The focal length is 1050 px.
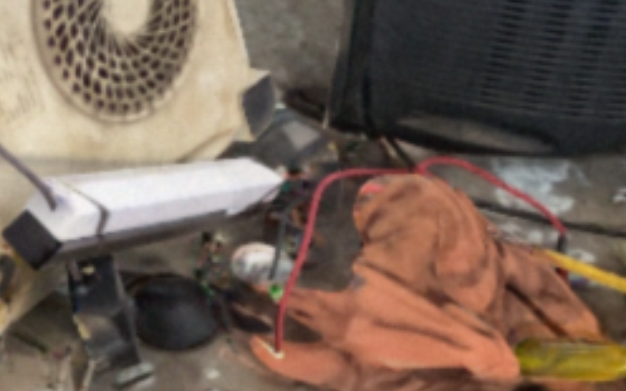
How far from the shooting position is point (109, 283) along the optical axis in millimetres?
563

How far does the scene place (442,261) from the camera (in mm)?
660

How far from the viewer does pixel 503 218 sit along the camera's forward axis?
2.523 feet

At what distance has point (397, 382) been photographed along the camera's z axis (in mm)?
619

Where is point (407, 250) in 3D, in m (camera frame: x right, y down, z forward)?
(0.060, 0.035, 0.665)

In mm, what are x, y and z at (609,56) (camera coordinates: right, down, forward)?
(201, -94, 702)

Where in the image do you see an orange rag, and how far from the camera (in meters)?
[427, 336], 0.607 meters

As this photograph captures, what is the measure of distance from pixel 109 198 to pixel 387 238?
206 millimetres

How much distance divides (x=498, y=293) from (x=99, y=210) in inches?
10.52

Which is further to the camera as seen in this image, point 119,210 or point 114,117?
point 114,117

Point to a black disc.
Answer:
(167, 326)

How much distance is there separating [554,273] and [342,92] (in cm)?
20.4

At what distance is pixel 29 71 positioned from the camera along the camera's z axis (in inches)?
22.62

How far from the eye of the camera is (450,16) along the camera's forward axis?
684 millimetres

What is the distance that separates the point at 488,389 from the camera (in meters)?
0.614

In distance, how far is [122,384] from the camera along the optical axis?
0.623 meters

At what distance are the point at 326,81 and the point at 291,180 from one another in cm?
15.5

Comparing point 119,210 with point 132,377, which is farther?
point 132,377
